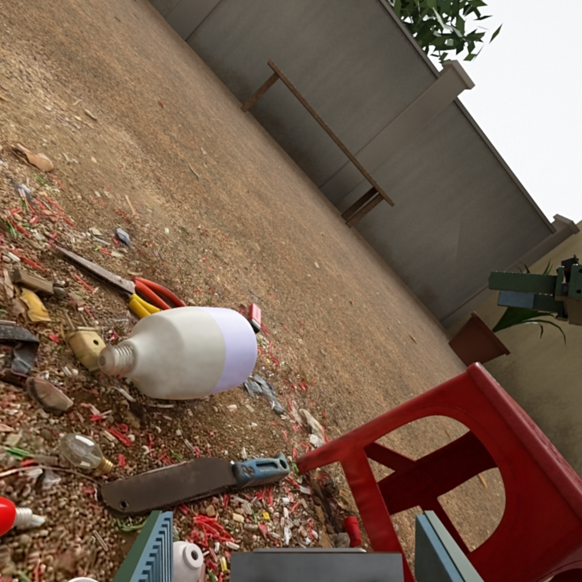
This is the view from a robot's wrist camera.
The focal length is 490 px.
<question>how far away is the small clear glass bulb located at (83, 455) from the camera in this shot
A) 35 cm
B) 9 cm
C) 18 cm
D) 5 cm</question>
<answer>A</answer>
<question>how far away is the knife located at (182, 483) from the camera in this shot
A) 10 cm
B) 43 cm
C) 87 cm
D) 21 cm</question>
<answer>B</answer>
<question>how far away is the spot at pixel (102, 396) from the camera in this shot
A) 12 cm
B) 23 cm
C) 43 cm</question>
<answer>C</answer>
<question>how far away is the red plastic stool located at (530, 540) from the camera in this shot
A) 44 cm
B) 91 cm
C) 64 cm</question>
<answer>A</answer>
